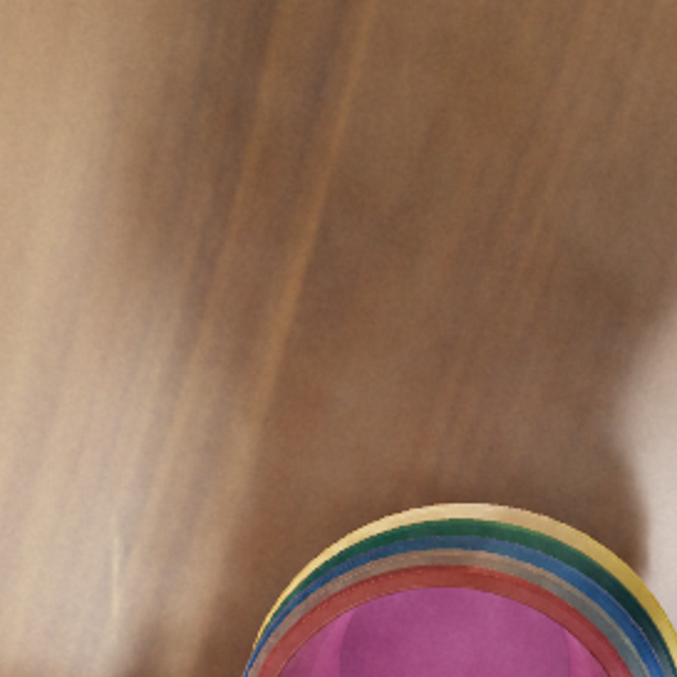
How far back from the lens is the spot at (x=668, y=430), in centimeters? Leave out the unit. 19.4
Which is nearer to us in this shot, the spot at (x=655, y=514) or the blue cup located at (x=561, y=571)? blue cup located at (x=561, y=571)
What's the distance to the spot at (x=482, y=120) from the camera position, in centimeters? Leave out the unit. 20.2
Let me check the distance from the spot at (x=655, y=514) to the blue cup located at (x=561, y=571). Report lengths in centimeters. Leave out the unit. 6.2
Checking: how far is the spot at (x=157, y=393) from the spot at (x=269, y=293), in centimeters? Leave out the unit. 3.4
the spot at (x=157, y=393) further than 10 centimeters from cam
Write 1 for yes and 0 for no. 1
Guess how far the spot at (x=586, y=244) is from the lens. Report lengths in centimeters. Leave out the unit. 19.8
